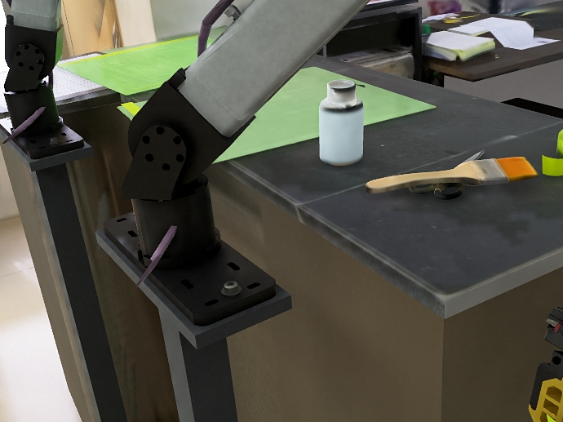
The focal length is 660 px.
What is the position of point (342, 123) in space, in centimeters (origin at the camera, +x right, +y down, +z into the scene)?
(6.6, -9.4, 70.9)

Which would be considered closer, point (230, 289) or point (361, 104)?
point (230, 289)

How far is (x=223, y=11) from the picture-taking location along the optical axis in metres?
0.436

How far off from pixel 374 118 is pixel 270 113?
0.497 ft

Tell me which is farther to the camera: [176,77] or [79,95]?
[79,95]

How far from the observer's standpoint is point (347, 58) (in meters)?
1.461

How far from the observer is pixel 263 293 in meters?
0.477

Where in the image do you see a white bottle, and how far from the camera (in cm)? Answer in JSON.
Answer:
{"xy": [339, 119], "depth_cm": 70.7}

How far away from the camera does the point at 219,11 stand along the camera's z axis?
0.435 m

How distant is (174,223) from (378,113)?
464 millimetres

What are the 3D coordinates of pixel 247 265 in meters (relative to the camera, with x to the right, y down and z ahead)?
(-0.026, 0.043, 0.510)

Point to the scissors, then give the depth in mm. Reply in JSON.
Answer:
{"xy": [459, 191], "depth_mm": 633}

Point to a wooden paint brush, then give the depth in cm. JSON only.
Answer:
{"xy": [503, 173], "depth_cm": 63.3}

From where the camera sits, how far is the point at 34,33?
2.689 feet

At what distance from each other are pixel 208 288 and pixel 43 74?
0.496m

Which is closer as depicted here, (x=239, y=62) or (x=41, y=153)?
(x=239, y=62)

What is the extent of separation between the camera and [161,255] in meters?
0.513

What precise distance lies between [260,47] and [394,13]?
108.5 centimetres

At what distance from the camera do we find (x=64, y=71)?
1.317 m

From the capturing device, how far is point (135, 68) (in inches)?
50.13
